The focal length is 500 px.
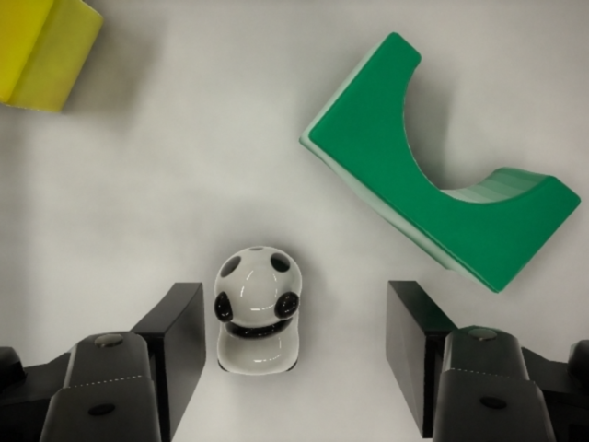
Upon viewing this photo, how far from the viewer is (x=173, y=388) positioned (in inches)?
3.80

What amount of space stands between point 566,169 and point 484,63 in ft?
0.129

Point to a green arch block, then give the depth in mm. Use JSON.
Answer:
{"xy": [442, 226], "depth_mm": 117}

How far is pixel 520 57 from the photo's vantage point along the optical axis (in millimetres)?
141

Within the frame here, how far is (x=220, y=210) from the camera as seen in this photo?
14.5cm

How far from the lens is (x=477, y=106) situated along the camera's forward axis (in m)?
0.143

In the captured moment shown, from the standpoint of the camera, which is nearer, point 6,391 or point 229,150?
point 6,391

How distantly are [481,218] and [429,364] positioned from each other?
0.041m

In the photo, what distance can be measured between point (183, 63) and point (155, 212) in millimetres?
42

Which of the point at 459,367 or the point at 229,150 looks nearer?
the point at 459,367

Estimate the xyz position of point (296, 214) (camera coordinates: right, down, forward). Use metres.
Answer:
(0.001, -0.002, 0.146)

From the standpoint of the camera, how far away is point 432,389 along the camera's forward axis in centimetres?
9.3

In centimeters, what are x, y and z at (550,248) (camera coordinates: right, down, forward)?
(7.6, 0.8, 15.0)

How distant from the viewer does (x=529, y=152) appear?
0.145m

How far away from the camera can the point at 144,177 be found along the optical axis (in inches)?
5.63

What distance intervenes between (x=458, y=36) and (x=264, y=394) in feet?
0.390

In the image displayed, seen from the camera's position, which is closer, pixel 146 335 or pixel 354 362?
pixel 146 335

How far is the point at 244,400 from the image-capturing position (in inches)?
6.08
